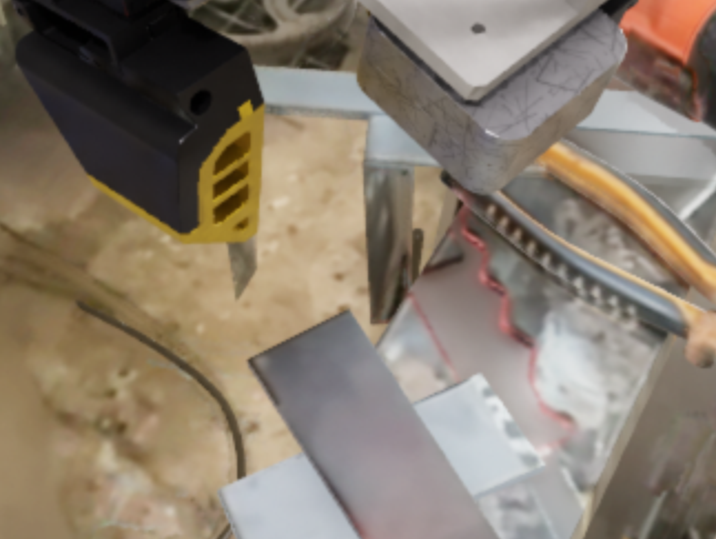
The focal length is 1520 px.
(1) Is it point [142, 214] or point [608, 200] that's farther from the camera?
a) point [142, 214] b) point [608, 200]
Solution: b) point [608, 200]
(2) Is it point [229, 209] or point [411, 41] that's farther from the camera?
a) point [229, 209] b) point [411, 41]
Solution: a) point [229, 209]
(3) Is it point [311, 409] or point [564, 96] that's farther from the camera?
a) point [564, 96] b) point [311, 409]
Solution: b) point [311, 409]
